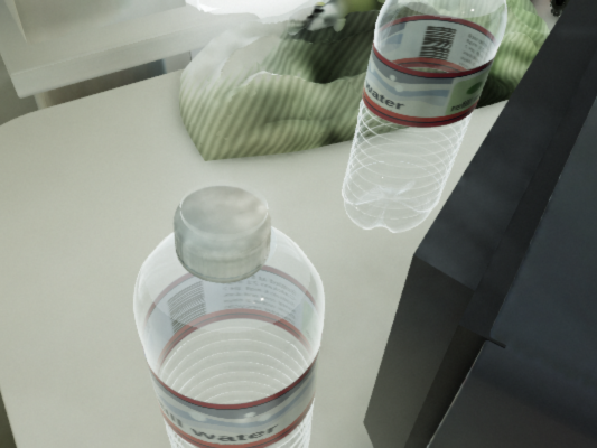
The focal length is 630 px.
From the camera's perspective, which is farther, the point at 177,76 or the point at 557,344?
the point at 177,76

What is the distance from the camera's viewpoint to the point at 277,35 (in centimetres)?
51.0

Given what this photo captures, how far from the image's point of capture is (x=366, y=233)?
431mm

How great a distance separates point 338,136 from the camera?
0.485 m

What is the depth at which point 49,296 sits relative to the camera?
1.271 feet

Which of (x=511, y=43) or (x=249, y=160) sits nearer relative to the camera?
(x=249, y=160)

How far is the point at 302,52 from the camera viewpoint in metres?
0.495

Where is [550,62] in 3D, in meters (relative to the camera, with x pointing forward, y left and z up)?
(0.266, -0.107, 0.068)

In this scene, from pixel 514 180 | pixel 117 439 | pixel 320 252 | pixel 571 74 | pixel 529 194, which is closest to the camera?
pixel 529 194

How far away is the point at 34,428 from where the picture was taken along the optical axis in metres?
0.334

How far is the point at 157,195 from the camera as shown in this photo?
44.5cm

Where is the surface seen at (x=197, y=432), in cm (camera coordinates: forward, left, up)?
(22.6, 3.6, -7.4)

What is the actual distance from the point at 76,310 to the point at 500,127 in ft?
0.879

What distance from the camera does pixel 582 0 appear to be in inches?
11.97

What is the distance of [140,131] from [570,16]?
0.316m

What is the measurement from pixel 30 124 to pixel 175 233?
0.364 m

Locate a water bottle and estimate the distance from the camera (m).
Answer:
[422, 114], 0.345 m

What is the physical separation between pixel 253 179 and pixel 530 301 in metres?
0.324
